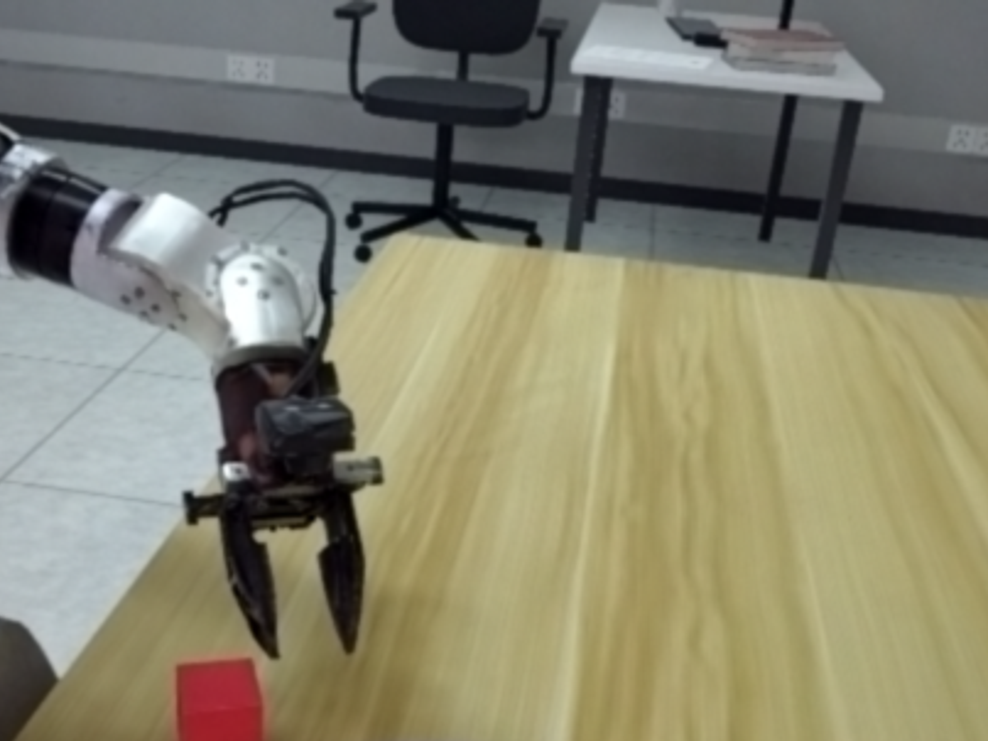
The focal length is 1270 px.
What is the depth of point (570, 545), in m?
0.83
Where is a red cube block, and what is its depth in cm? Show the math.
Pixel: (234, 693)
Endpoints: (176, 721), (264, 713)
Span in the image = sqrt((264 - 176)^2 + (721 - 713)^2) = 88 px
Actual span ≈ 4.1 cm
Depth = focal length * actual span / span in the image = 1270 * 4.1 / 88 = 59.2 cm
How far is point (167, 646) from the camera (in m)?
0.70
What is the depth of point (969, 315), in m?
1.34
